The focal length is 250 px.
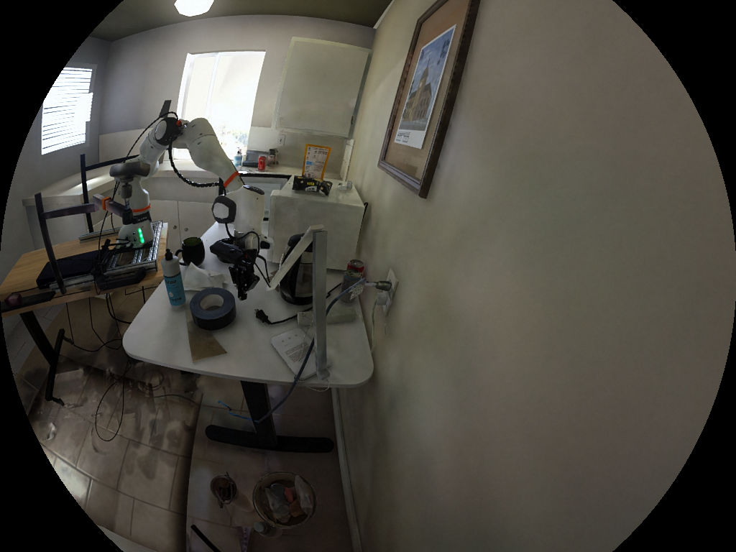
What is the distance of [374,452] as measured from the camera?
2.122 ft

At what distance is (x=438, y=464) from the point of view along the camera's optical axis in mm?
344

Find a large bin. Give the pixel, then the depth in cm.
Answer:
(271,491), 54.0 cm

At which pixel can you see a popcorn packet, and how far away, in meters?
(314, 185), 0.977 meters

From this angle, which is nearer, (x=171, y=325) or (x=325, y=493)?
(x=171, y=325)

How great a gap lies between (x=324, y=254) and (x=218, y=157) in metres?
0.536

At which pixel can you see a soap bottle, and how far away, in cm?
(169, 270), 59.9 cm

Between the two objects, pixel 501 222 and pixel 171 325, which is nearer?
pixel 501 222

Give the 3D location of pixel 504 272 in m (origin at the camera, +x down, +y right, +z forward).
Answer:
(-0.005, 0.173, 0.291)

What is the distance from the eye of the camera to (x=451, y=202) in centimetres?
42.9

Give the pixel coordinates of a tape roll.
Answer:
[199,311]

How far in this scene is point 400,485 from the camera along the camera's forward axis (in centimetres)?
45.0

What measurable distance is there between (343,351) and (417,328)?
313mm

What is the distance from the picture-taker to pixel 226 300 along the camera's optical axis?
0.709 metres

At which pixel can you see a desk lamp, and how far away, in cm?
[321,361], 61.2 cm

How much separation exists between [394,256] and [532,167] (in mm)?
469

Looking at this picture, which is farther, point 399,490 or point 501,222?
point 399,490

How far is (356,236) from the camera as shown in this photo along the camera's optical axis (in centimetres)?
103.9

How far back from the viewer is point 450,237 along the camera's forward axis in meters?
0.425

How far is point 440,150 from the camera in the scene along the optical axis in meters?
0.466

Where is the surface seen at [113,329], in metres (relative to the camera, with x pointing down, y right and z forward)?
(0.393, -1.864, 1.166)

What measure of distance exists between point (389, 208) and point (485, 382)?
0.595 m

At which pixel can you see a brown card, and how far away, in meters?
(200, 341), 0.610 meters
